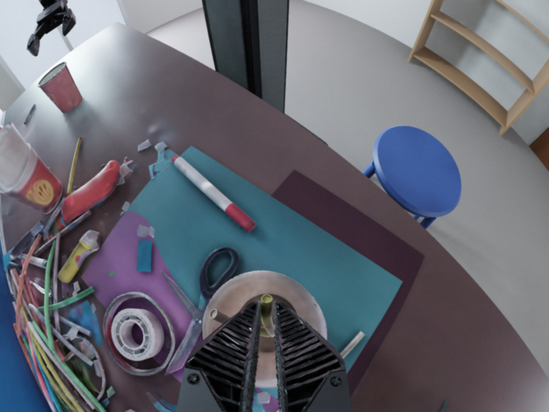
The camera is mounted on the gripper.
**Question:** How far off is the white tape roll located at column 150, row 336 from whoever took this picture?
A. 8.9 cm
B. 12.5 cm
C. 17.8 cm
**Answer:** C

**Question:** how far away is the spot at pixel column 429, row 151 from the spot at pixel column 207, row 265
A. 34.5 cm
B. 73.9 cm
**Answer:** B

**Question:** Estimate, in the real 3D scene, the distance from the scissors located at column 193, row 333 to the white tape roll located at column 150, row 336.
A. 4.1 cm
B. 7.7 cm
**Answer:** A

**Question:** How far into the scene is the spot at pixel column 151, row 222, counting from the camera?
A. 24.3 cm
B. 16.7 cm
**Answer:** A

